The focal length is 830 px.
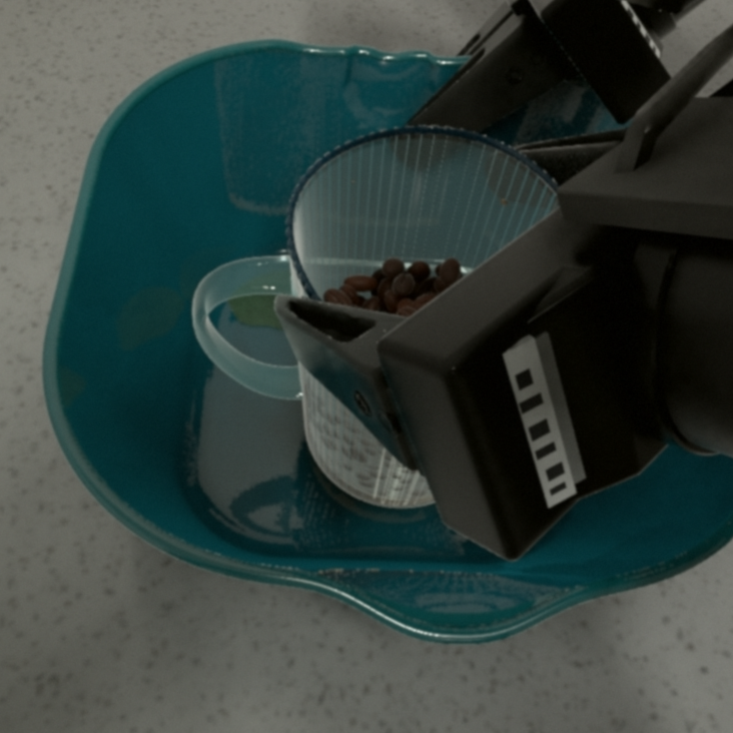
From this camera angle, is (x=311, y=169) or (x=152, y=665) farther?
(x=152, y=665)

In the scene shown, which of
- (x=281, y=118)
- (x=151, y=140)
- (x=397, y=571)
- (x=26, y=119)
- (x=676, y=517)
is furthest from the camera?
(x=26, y=119)

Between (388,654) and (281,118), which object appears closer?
(388,654)

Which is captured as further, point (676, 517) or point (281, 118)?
point (281, 118)

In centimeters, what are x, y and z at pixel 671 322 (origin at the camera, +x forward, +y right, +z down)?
(14.1, 5.2, -0.7)

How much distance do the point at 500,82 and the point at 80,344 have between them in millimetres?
177

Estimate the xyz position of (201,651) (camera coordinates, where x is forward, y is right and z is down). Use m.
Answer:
(0.281, -0.056, 0.097)

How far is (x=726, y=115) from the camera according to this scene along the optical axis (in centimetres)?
15.3

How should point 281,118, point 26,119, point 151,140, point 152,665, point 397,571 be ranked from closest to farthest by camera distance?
point 397,571 < point 152,665 < point 151,140 < point 281,118 < point 26,119

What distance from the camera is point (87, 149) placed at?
15.52 inches

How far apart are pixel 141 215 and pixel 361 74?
101mm

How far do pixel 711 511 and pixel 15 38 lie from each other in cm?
40.0

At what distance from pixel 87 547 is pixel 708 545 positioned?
8.11 inches

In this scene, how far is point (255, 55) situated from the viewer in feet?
1.015

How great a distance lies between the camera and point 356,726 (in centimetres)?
27.3

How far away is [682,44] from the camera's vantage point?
19.11 inches

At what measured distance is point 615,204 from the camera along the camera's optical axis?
5.60 inches

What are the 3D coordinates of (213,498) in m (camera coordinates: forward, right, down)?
(0.306, -0.056, 0.049)

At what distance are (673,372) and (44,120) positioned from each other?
0.353 meters

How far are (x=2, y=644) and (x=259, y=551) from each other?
0.293 ft

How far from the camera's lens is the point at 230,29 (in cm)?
45.0

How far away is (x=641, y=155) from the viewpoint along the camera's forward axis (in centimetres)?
14.7

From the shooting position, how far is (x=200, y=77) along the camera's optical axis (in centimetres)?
30.4
